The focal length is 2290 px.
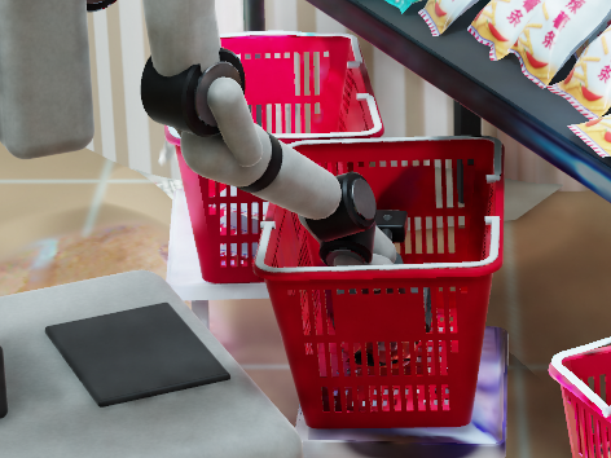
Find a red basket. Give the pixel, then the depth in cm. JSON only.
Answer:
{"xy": [337, 89], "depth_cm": 305.8}

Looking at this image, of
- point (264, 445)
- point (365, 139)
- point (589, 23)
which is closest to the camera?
point (264, 445)

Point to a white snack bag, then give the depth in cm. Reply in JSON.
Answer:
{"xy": [580, 12], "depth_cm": 252.0}

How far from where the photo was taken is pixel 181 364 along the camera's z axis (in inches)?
97.75

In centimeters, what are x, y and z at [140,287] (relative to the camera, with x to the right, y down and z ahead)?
(-19.3, 6.9, 267.7)

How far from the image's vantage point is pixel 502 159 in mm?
2625

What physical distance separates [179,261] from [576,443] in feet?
2.768

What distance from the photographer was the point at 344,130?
299.2 cm

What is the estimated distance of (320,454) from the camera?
248.4 centimetres

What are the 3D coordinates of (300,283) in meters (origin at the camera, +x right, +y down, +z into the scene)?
(-0.005, 0.058, 2.393)

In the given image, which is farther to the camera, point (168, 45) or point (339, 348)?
point (339, 348)

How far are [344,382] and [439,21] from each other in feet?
1.595

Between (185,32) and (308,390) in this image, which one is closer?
(185,32)

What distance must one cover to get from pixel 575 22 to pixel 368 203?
0.323 metres

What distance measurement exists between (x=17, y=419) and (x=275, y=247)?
339mm

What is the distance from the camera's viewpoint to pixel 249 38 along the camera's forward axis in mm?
3036

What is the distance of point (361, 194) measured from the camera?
94.91 inches

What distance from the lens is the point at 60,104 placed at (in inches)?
89.74

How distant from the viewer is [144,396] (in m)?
2.428
